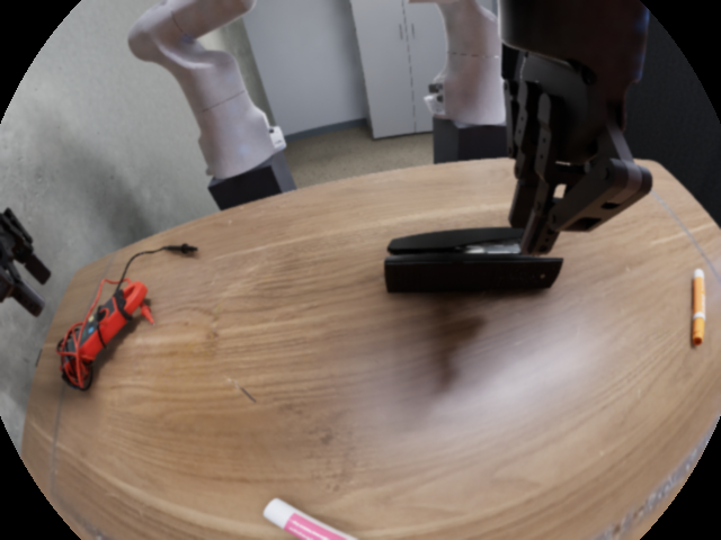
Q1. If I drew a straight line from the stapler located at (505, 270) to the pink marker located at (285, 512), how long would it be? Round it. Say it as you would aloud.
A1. twenty-four centimetres

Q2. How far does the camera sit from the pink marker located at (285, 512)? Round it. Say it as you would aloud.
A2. twelve centimetres

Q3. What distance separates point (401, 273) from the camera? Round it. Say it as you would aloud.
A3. twenty-one centimetres

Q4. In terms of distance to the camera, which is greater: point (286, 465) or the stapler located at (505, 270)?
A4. the stapler located at (505, 270)

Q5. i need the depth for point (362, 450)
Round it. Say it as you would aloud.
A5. fifteen centimetres

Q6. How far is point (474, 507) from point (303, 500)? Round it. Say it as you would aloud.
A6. eleven centimetres

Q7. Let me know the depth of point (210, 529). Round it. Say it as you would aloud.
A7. eleven centimetres

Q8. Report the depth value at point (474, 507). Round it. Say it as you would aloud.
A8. eleven centimetres

